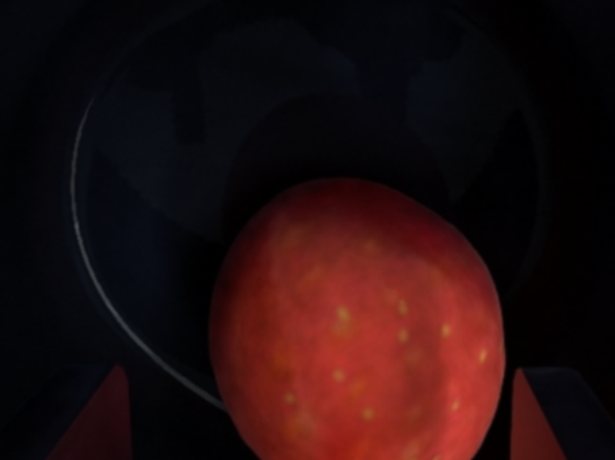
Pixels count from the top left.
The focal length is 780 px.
(1) Planning a pinch grasp on the red fruit at <337, 283>: how wide is it? Answer in mm.
Solution: approximately 49 mm
(2) Could you estimate how far the red fruit at <337, 283> is from the camera? Answer in mm.
Solution: approximately 107 mm
